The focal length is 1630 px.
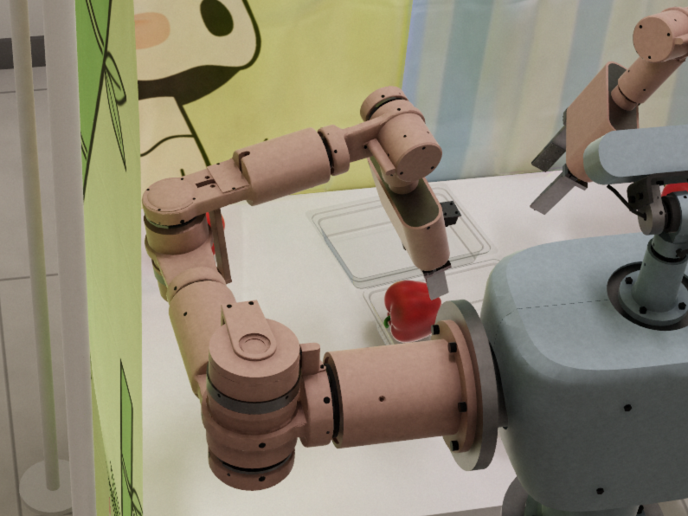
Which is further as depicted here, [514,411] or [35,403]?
[35,403]

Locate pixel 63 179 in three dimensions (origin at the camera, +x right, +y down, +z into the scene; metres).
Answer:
(-0.234, -0.065, 1.355)

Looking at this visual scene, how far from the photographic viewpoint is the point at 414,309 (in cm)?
217.9

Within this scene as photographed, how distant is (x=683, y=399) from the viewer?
1522 mm

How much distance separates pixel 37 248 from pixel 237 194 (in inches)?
30.47

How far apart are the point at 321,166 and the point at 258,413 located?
1.353 feet

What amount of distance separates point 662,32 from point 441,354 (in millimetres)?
661

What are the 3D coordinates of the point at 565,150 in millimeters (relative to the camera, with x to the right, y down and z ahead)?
(313, -152, 2307)

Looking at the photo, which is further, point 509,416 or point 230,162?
point 230,162

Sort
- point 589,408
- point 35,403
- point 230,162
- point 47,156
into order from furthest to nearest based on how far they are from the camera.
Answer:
point 47,156 > point 35,403 > point 230,162 > point 589,408

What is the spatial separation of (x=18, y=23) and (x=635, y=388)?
3.549 ft

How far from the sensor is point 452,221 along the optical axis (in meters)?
2.086

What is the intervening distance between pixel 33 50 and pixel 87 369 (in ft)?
7.679

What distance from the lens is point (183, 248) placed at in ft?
5.917

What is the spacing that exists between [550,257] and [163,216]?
444 mm

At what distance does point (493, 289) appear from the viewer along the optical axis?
61.35 inches

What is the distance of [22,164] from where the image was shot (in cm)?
237.0

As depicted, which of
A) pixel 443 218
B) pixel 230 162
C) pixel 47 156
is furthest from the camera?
pixel 47 156

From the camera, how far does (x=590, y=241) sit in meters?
1.604

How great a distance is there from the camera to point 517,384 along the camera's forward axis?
59.63 inches

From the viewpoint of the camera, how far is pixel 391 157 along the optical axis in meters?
1.834

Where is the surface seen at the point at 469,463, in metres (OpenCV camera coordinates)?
(0.121, 0.198, 1.570)
